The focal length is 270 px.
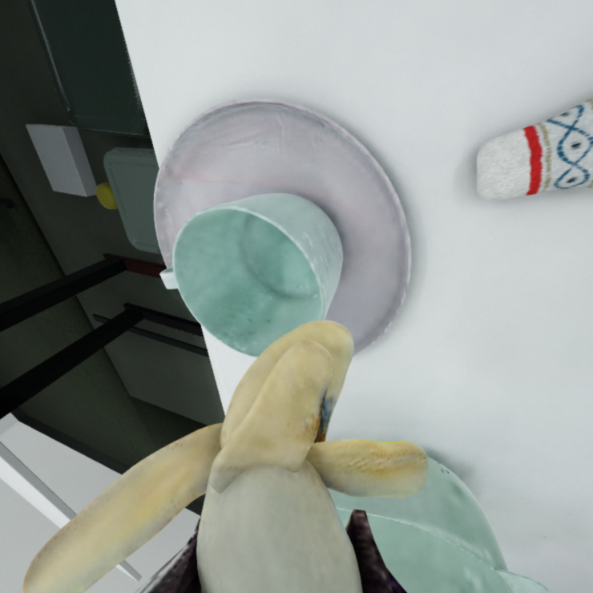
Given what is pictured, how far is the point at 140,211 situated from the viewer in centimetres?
89.6

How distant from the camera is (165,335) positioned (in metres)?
1.497

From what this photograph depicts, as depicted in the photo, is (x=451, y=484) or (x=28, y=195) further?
(x=28, y=195)

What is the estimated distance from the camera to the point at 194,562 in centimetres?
7.3

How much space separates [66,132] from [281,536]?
139.1cm

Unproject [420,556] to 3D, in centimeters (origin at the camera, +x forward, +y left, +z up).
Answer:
(36.0, -16.4, -34.4)

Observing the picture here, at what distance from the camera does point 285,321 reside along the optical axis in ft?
0.863

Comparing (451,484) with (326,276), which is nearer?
(326,276)

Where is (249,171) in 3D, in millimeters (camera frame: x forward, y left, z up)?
(241, 42, 113)

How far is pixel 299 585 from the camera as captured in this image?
0.202 ft

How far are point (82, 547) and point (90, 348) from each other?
1.399 metres

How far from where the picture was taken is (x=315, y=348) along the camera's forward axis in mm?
106

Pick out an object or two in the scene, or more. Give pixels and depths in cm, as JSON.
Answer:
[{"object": "red ketchup bottle", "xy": [572, 155], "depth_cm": 13.8}, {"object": "green cup", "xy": [272, 251], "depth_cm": 27.0}]

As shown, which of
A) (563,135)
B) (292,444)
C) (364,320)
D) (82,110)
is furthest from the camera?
(82,110)

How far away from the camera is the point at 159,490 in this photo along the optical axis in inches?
3.66

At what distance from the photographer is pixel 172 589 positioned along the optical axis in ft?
0.220

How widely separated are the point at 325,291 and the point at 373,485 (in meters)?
0.110

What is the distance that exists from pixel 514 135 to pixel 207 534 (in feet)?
0.748
